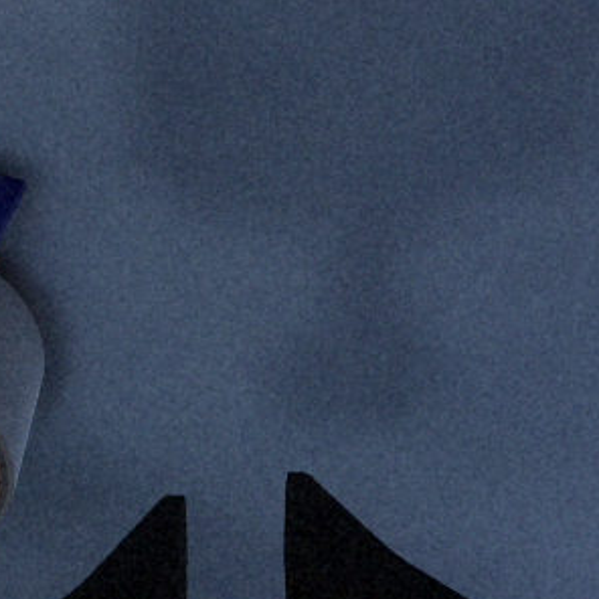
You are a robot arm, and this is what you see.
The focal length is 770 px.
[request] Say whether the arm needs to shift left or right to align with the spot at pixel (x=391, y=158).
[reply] right
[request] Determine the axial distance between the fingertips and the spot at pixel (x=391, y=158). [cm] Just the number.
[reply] 10.8
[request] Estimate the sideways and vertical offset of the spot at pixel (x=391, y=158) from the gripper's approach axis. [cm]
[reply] 4.0 to the right / 2.8 up
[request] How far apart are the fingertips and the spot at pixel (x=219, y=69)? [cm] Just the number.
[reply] 11.5
